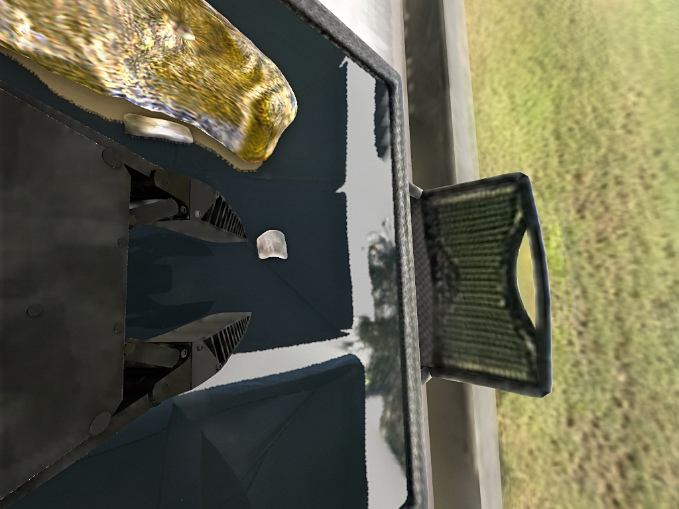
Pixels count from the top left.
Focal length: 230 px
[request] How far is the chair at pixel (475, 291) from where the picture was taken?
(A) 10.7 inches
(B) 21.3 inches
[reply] B
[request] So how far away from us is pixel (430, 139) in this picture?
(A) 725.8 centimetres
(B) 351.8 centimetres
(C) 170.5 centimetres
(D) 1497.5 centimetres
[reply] C
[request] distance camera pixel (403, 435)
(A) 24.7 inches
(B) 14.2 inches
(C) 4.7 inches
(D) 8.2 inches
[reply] B
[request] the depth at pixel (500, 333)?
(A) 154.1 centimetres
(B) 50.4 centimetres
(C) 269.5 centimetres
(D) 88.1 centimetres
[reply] B
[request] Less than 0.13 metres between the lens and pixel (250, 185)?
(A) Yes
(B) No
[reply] B
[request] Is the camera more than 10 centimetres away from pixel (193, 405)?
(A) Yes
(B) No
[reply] A
